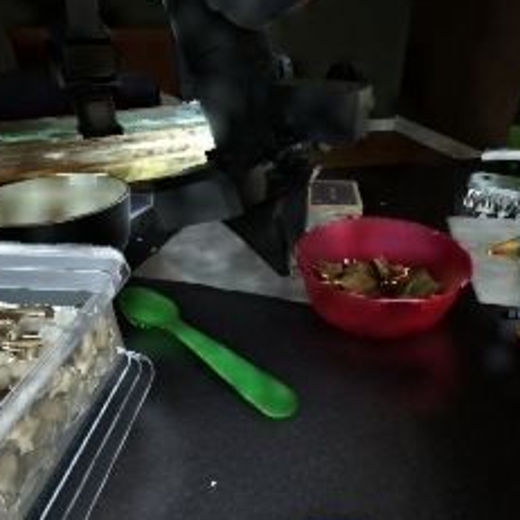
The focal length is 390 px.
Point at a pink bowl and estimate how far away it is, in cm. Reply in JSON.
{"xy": [444, 255], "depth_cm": 29.4}
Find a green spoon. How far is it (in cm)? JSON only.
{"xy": [260, 381], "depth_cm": 22.5}
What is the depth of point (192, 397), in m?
0.224
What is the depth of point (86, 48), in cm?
51.0
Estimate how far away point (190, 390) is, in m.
0.228
